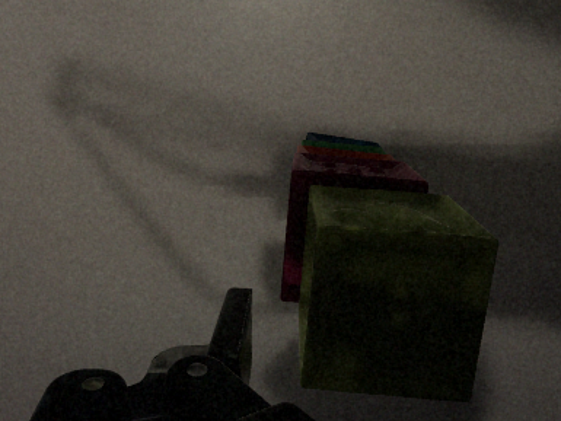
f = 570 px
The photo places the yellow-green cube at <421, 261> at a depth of 172 millimeters.
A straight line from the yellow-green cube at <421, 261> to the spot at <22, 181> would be 370 millimeters long.
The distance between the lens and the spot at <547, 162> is 428 millimeters.
